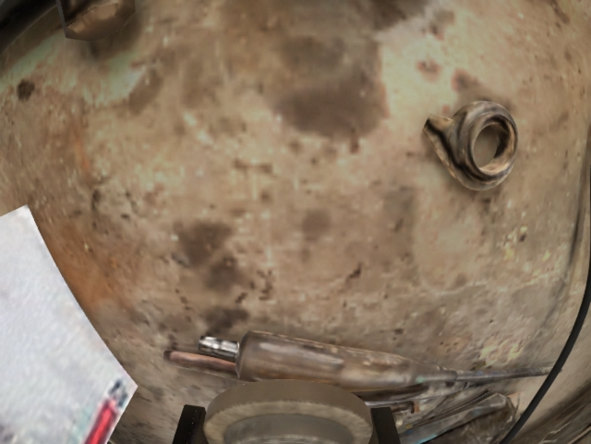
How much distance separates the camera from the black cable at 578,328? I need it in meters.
It's roughly 0.143 meters from the lens.

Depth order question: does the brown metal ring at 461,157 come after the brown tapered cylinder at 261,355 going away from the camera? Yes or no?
No.

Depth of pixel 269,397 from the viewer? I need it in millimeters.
Maybe 72 millimeters.

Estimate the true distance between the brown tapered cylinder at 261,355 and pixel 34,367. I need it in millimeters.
Close to 145 millimeters.

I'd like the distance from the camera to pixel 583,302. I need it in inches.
It's about 5.6 inches away.

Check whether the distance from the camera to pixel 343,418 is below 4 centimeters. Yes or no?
No.

